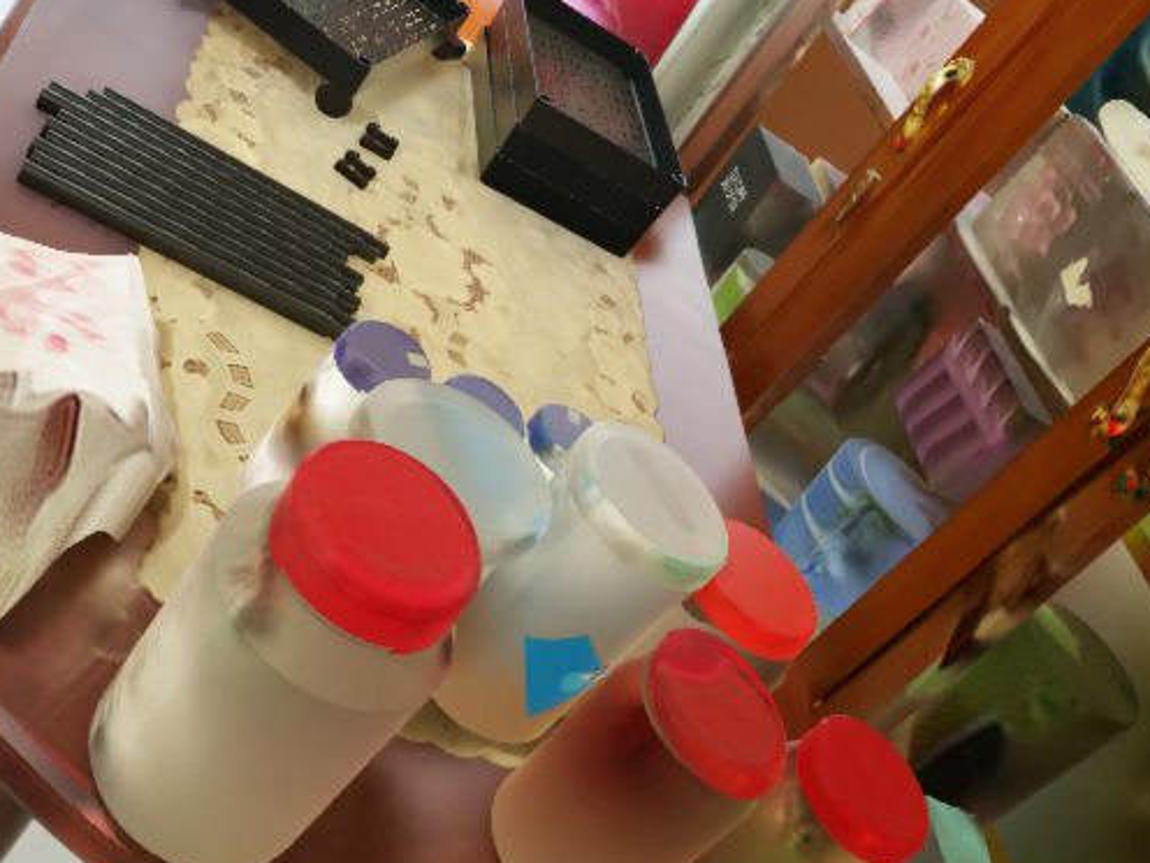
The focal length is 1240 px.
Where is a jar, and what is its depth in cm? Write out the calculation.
Position in the image: (239, 780)
Opposite edges: (157, 613), (350, 781)
Size in the image = sqrt((350 - 157)**2 + (781 - 613)**2) = 256 px
Physical size ~ 11.4 cm
Depth = focal length * physical size / size in the image = 1240 * 11.4 / 256 = 55.2 cm
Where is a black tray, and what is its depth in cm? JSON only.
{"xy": [534, 189], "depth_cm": 128.7}
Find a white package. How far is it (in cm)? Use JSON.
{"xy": [45, 339], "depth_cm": 66.2}
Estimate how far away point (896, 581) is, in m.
1.020
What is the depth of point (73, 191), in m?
0.851
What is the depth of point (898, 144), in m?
1.225
